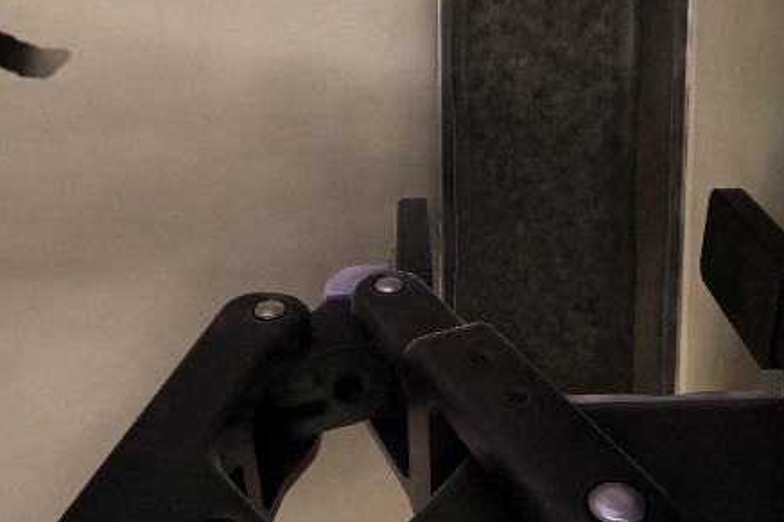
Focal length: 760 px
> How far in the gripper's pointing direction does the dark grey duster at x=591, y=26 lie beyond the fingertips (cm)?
About 1.8 centimeters along the axis.
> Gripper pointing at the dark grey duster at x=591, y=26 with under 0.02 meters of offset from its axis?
No
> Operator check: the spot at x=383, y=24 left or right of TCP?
Confirmed: left.
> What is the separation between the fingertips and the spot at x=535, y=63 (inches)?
My estimate: 1.5 inches.
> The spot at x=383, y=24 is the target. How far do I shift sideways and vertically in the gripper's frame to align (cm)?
Shift 4.1 centimeters to the left and 4.0 centimeters up.
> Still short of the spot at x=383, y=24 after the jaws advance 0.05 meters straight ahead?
No
